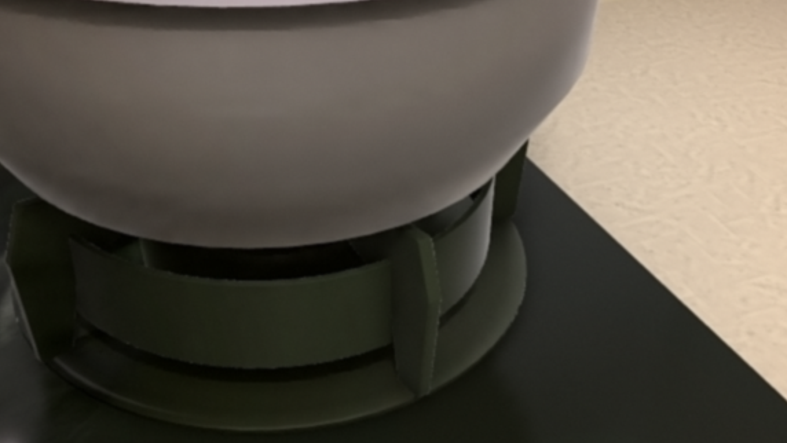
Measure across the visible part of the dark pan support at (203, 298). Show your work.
Real size ≈ 18.3 cm
Endpoints: (23, 319), (482, 266)
Size in pixels = sqrt((482 - 23)^2 + (319 - 266)^2) = 462 px
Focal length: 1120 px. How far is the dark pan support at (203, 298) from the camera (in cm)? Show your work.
Depth = focal length * real size / size in pixels = 1120 * 18.3 / 462 = 44.4 cm
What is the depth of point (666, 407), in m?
0.439
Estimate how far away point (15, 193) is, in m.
0.554
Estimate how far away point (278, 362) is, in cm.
42.5
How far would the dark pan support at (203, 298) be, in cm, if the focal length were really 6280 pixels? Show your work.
Depth = focal length * real size / size in pixels = 6280 * 18.3 / 462 = 248.8 cm
